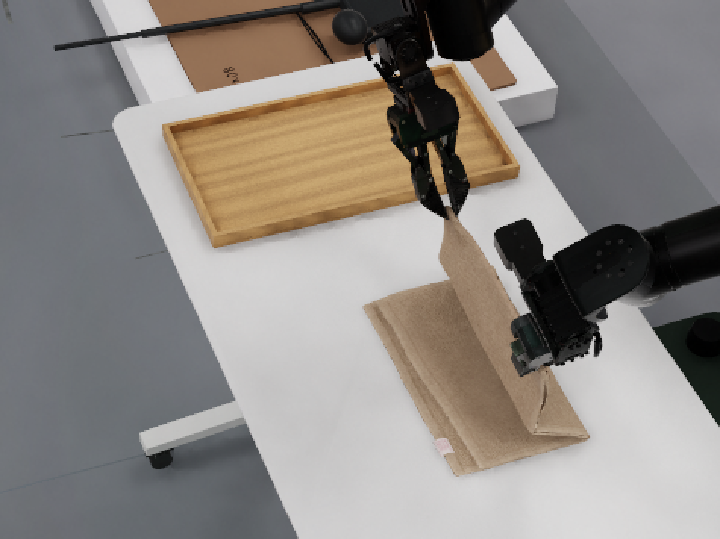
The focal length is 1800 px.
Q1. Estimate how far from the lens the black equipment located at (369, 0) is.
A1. 4.07 m

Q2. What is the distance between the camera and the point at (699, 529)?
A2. 2.32 m

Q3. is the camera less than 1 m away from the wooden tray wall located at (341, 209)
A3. No

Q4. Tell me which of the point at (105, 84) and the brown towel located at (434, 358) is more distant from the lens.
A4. The point at (105, 84)

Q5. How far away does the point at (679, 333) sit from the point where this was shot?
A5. 3.20 m

